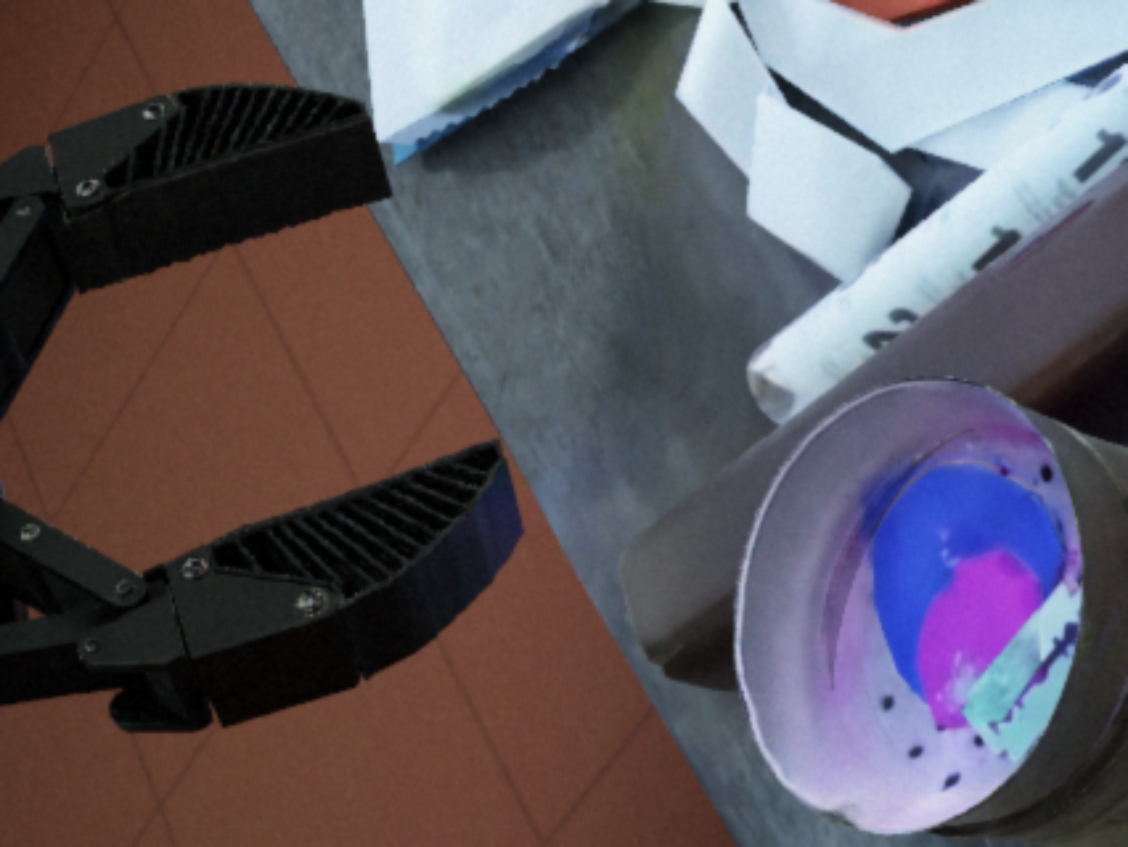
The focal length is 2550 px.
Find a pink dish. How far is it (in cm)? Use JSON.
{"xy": [785, 578], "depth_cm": 62.6}
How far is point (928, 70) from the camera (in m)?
0.728
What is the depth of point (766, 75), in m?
0.769
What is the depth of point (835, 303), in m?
0.701
